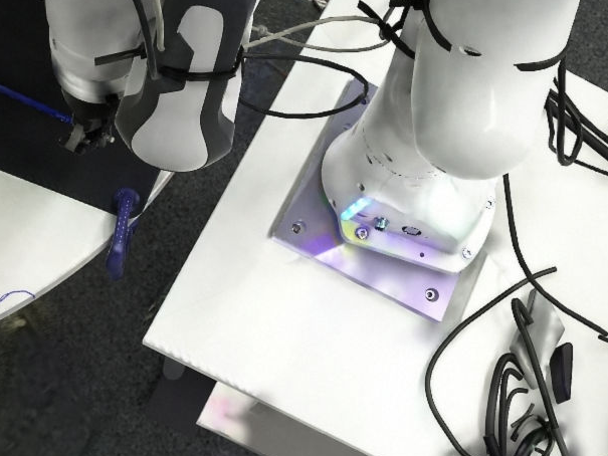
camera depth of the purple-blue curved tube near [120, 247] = 97 cm.
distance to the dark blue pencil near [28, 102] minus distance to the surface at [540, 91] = 35 cm.
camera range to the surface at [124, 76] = 78 cm.
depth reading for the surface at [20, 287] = 95 cm.
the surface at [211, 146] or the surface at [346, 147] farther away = The surface at [346, 147].
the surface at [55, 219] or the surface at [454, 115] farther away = The surface at [55, 219].
